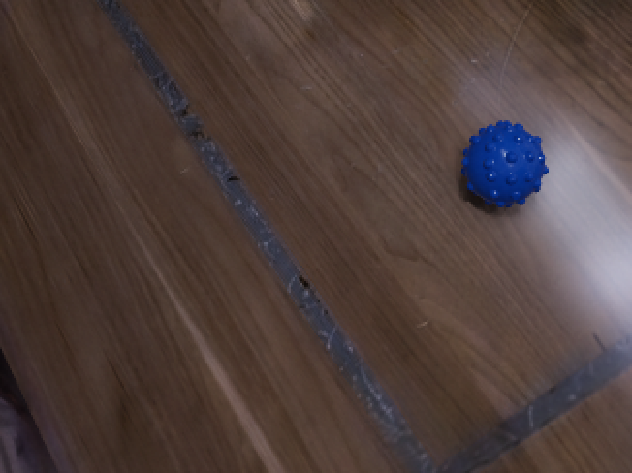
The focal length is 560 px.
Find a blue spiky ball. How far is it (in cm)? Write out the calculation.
Pixel: (503, 148)
Edge pixels: (469, 141), (540, 189)
Size in pixels = √((540 − 469)² + (189 − 141)²) = 86 px
Real size ≈ 6.1 cm
Depth = focal length × real size ÷ size in pixels = 560 × 6.1 ÷ 86 = 39.7 cm
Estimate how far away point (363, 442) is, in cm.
43.0
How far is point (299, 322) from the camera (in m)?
0.457
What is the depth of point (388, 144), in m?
0.463
